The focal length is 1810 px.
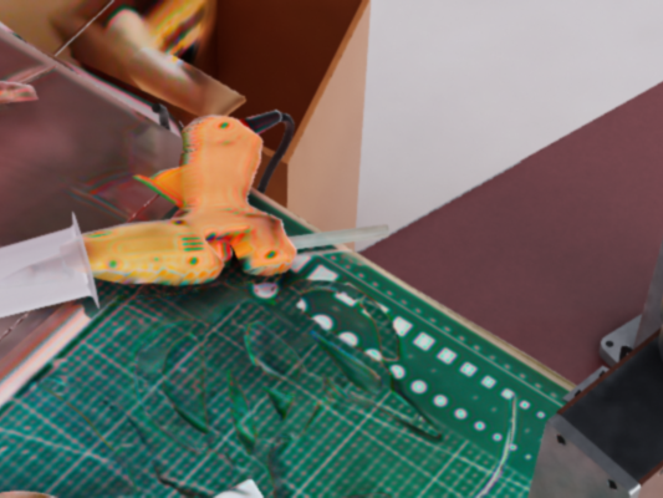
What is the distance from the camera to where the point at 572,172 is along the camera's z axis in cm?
165.7

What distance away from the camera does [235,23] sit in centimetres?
181.3

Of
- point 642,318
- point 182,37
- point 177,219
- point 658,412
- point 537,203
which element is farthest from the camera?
point 182,37

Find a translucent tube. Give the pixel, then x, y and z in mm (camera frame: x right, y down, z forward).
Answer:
[9, 270], at (-174, 12, 978)

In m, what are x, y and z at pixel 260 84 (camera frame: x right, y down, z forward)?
(-0.072, -0.168, 1.852)

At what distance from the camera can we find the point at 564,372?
1.514m

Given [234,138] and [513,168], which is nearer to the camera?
[234,138]

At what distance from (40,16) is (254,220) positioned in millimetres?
681

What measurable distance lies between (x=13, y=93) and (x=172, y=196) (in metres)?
0.125

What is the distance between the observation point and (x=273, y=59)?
1.811 m

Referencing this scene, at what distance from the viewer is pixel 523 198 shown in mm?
1635

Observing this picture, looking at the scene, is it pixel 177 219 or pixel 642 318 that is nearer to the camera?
pixel 177 219

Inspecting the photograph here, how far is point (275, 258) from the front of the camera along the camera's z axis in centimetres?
100.9

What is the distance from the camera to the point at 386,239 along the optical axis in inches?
62.98

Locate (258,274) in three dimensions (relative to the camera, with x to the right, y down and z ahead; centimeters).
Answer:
(-4.1, 1.4, 101.3)

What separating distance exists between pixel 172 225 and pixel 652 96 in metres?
0.824

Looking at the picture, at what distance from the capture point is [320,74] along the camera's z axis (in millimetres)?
1776

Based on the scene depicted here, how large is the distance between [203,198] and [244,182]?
0.084 ft
